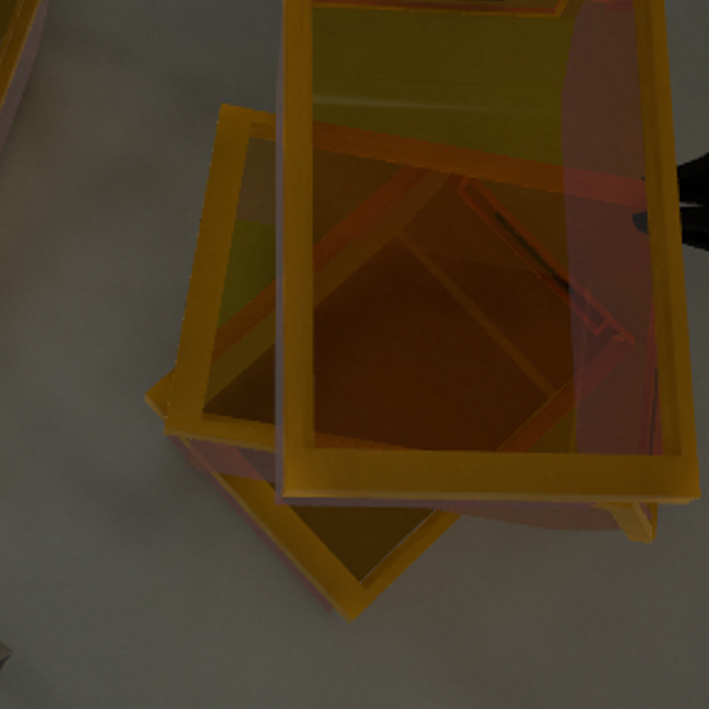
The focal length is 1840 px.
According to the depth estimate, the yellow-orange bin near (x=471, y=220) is 81 cm from the camera.
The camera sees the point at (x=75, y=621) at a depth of 99 cm.
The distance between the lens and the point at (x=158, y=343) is 104 cm.
